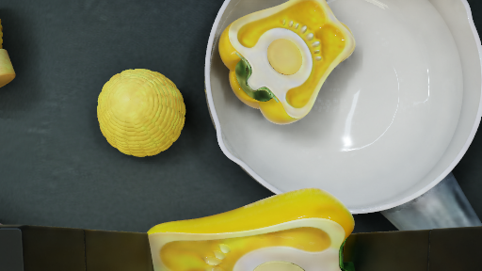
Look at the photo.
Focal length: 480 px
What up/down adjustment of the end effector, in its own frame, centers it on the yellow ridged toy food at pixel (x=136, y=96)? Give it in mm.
up 43
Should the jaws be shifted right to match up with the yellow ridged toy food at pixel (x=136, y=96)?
no
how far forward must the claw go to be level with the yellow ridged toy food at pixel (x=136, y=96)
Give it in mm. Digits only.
47
